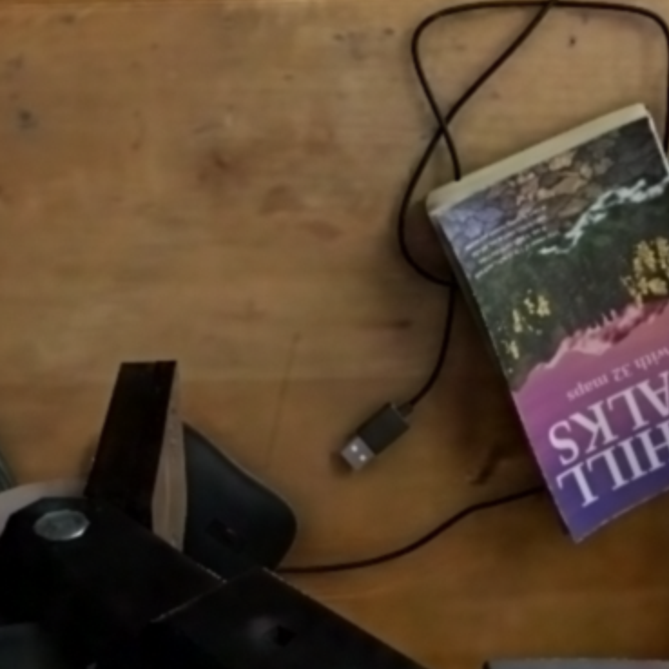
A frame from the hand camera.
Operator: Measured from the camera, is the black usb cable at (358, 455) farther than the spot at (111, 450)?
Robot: yes
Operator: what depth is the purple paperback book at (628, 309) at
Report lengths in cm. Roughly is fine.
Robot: 57 cm
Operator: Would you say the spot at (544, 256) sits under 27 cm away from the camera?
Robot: no
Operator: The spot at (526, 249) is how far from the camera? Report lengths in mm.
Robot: 555 mm
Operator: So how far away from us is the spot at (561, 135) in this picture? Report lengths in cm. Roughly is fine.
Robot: 57 cm
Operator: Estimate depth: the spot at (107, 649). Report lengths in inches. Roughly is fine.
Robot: 4 in
